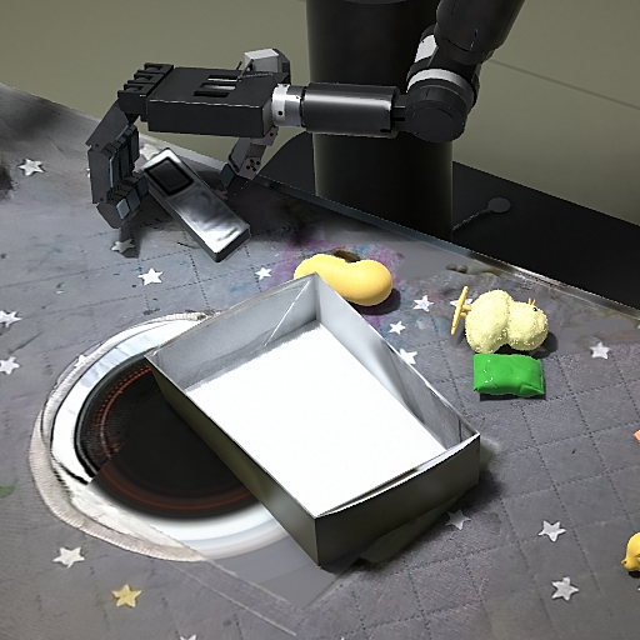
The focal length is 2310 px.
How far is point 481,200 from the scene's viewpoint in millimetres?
2950

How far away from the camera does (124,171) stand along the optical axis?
2.381 meters

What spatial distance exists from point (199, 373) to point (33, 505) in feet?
0.709

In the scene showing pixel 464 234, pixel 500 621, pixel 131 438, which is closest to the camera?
pixel 500 621

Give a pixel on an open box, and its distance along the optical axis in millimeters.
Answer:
[298, 435], 2207 millimeters

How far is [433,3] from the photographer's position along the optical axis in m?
2.402

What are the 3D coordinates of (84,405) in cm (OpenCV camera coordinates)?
(-22.9, 8.3, 225.1)

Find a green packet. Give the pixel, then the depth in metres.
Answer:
(495,370), 2.226 metres

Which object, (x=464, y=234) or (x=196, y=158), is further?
(x=464, y=234)

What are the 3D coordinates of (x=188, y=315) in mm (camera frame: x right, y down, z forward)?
(-133, -4, 2334)

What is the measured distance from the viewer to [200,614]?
2.062 m

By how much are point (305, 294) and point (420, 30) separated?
0.328 m

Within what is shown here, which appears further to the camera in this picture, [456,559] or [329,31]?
[329,31]

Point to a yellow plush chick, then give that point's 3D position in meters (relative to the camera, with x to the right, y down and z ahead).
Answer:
[501, 313], at (0.177, -0.007, 2.251)

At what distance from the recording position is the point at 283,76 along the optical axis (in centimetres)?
233.4

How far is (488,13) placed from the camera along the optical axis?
84.36 inches

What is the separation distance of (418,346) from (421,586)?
0.303 m

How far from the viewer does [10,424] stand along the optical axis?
2.237 meters

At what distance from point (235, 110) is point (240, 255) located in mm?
189

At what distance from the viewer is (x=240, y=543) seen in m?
2.119
